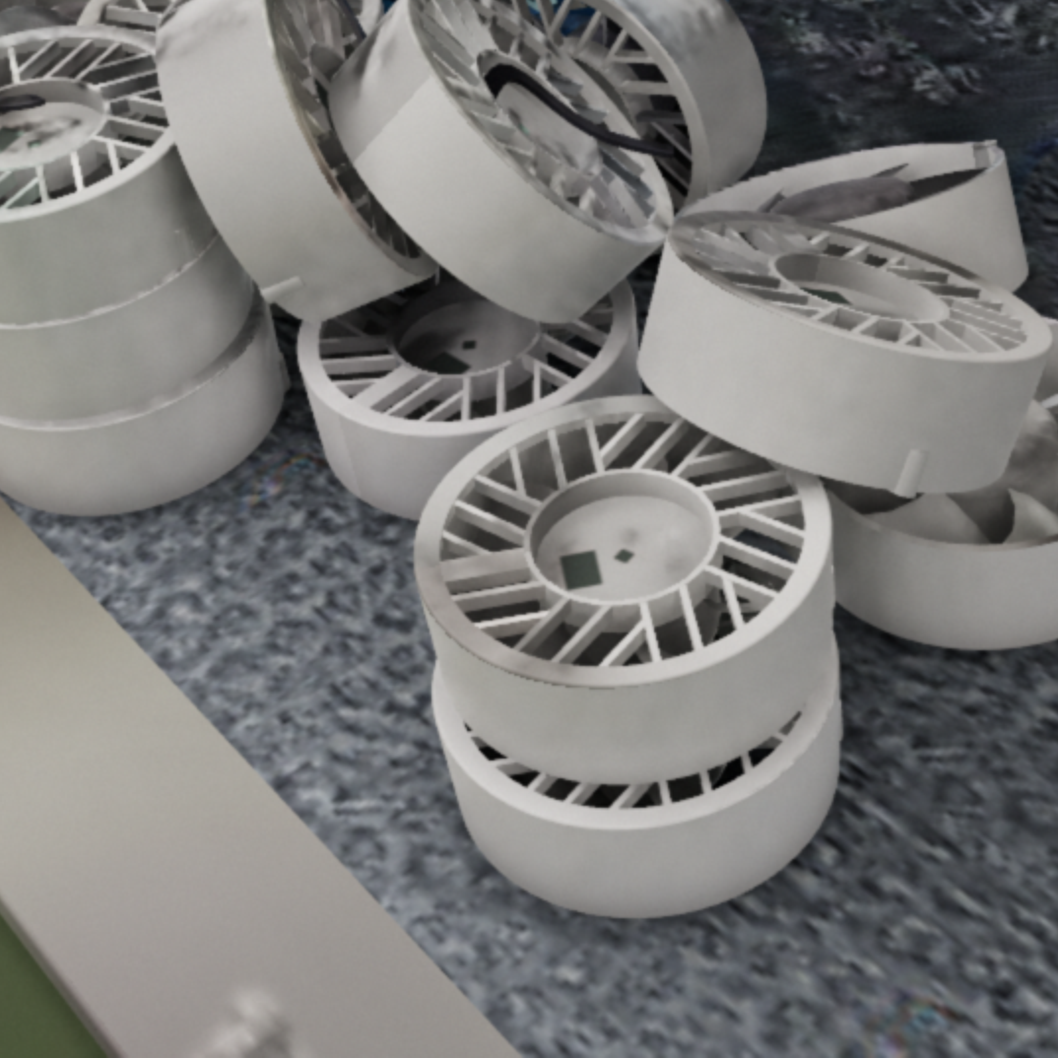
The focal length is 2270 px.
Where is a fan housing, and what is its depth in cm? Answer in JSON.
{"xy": [542, 558], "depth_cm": 41.5}
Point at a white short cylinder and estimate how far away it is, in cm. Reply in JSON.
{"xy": [739, 322], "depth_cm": 40.4}
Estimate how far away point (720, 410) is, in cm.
41.0
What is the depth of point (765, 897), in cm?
41.2
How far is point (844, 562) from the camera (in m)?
0.452
